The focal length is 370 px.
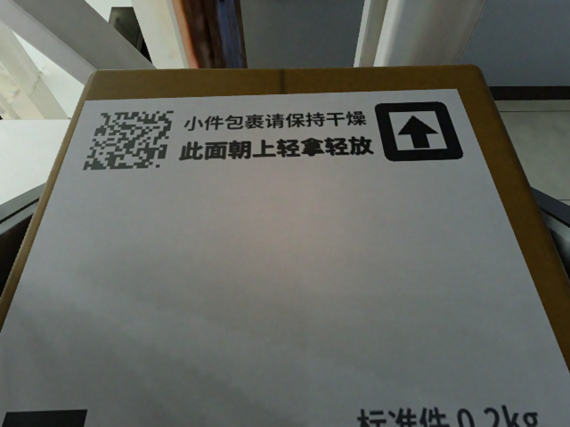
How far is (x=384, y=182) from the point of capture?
62 millimetres

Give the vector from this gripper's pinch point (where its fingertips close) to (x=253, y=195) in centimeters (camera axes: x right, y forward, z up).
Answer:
(-0.4, -2.7, 0.4)

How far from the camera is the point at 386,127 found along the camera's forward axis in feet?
0.225

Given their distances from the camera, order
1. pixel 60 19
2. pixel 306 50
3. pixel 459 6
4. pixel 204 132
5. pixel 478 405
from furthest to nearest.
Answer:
1. pixel 306 50
2. pixel 60 19
3. pixel 459 6
4. pixel 204 132
5. pixel 478 405

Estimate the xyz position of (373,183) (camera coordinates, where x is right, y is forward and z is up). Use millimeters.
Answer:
(15, 62, 5)

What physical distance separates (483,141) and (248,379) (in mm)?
56

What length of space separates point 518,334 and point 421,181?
26 millimetres

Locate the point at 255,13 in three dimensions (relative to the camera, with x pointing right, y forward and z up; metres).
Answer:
(-0.138, 1.722, 0.927)

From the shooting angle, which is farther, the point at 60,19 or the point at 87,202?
the point at 60,19

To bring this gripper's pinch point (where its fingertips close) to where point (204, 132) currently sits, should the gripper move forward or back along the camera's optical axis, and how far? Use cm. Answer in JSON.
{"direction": "back", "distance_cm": 1.9}

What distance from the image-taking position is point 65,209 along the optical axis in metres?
0.060

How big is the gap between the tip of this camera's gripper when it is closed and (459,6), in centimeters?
9.0

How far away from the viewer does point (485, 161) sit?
0.211 ft

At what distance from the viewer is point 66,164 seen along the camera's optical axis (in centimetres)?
6.5

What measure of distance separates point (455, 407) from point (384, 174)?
3.5cm

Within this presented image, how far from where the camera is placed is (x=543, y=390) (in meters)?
0.045

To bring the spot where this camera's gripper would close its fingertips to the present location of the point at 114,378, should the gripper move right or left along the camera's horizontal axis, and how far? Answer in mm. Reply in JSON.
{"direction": "left", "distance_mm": 20}

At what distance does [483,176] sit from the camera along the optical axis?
0.205 ft

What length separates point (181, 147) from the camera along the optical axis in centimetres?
6.7

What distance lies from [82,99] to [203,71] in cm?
2.5

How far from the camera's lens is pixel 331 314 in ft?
0.166

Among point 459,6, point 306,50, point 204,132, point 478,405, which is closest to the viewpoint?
point 478,405

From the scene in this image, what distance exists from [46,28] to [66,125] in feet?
0.116

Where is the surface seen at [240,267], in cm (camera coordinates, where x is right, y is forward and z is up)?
(-0.6, 5.4, -0.8)

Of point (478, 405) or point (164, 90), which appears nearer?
point (478, 405)
